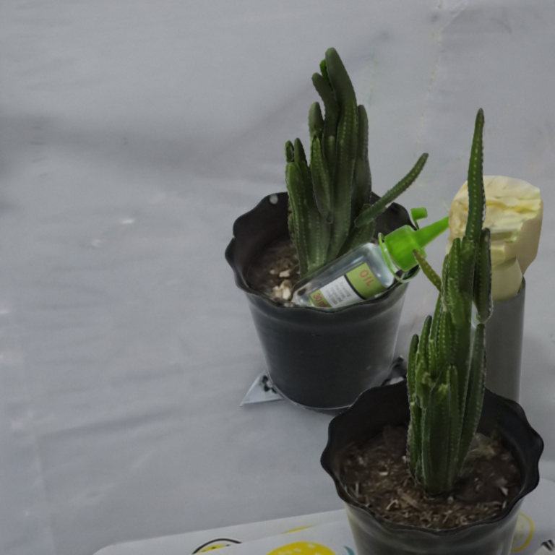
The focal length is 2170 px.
Input: Distance from camera: which is greater, the lemon placemat at (209, 536) or point (142, 252)?
Output: The more distant is point (142, 252).
Input: Depth to point (289, 183), please. Give it in meters.
Output: Its depth is about 1.27 m.
Input: Depth to point (352, 503), please. Give it in meters.
Output: Close to 1.14 m.
Input: what depth is point (12, 353) at
Give it in meters.
Output: Somewhere near 1.39 m.
